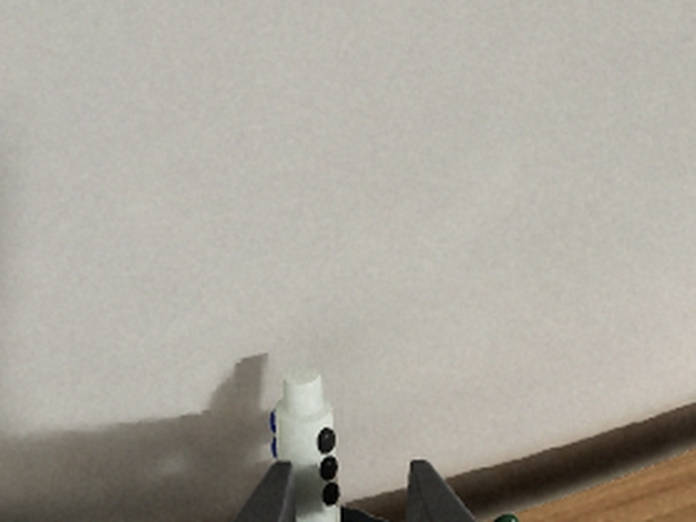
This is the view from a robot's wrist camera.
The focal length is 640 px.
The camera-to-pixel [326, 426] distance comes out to 10.5 centimetres.
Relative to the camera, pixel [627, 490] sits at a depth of 23.6 centimetres.
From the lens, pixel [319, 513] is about 10.9 centimetres away.
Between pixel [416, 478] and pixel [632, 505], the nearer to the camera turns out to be pixel [416, 478].
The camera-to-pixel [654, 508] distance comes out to 23.3 centimetres.
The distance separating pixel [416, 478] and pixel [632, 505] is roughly 18.7 centimetres.
